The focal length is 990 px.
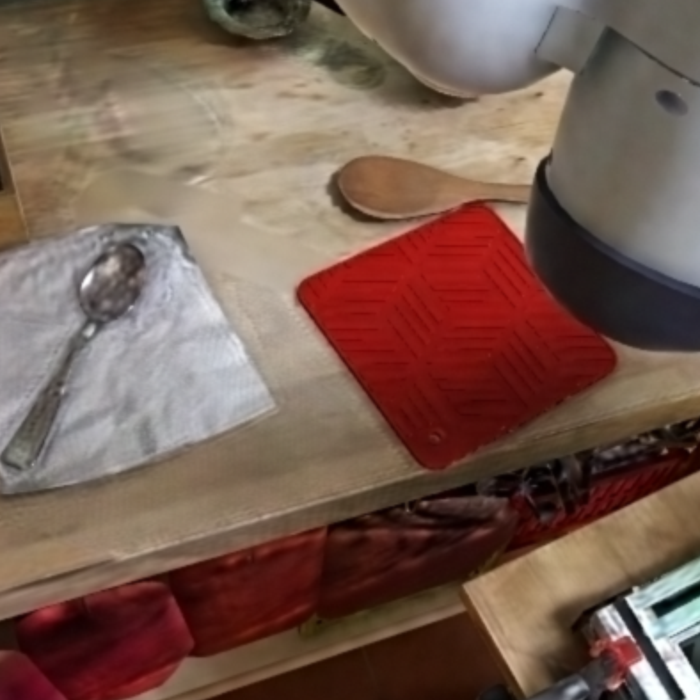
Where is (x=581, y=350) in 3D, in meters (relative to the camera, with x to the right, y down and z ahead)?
(0.177, 0.001, 0.752)

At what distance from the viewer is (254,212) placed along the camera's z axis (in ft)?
2.64

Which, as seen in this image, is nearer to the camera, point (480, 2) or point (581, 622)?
point (480, 2)

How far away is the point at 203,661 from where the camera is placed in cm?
113.9

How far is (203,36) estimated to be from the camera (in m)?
0.91

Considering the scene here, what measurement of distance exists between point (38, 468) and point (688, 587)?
45.1 centimetres

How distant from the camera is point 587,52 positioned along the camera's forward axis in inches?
13.26

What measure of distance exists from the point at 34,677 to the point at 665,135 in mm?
694

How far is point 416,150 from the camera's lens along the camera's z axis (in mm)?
858

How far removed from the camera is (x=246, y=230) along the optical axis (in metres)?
0.79

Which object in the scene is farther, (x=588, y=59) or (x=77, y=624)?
(x=77, y=624)

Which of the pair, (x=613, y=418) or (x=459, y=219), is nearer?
(x=613, y=418)

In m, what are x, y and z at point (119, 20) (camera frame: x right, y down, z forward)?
(-0.202, -0.290, 0.914)

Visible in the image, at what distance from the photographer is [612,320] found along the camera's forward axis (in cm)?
36.2

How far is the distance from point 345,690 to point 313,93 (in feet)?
3.15

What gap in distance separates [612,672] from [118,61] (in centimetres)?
64.1

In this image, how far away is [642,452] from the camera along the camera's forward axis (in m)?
0.90

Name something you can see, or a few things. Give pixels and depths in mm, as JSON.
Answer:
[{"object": "wooden spoon", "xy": [418, 190], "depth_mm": 826}, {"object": "wrinkled square sheet", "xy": [127, 366], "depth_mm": 711}, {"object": "metal spoon", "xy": [105, 302], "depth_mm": 738}, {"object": "red mat", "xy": [414, 301], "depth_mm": 765}]
